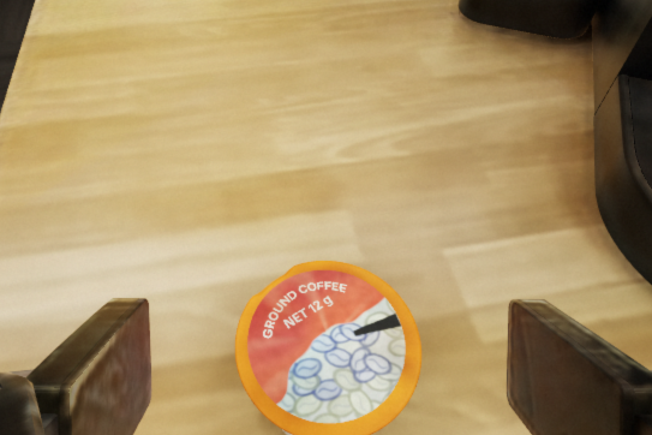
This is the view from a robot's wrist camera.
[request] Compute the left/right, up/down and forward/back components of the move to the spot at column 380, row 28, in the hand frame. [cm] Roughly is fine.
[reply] right: 5; up: 11; forward: 21
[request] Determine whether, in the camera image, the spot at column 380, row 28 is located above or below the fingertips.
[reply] above
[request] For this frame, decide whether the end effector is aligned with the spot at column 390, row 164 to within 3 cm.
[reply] no
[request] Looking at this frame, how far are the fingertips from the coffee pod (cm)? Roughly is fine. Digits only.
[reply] 3
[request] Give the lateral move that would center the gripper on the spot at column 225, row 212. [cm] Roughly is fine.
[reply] left: 4
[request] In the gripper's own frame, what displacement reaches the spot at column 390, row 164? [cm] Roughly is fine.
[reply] right: 4; up: 3; forward: 13
